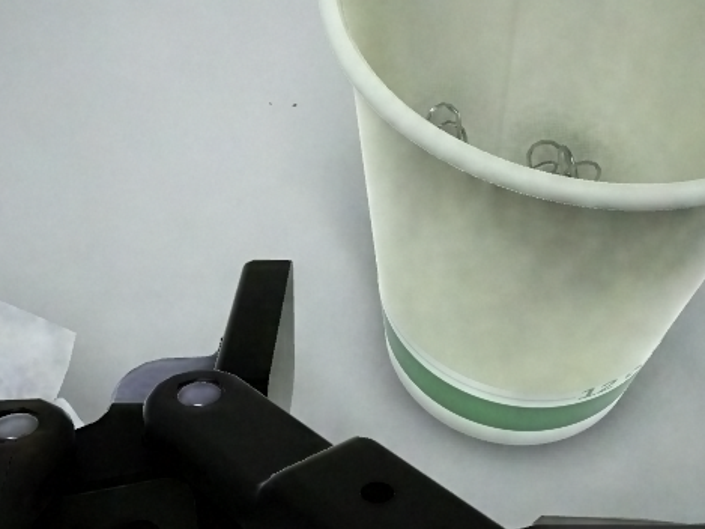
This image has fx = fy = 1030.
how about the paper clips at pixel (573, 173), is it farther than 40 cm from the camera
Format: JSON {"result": false}
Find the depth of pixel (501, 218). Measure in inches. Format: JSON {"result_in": 6.0}
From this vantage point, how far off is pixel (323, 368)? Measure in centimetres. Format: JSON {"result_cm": 24.3}
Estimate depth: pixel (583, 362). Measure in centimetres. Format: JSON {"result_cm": 19.2}
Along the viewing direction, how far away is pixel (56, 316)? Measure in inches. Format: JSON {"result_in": 9.9}
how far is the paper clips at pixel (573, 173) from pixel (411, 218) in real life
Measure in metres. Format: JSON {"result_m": 0.072}
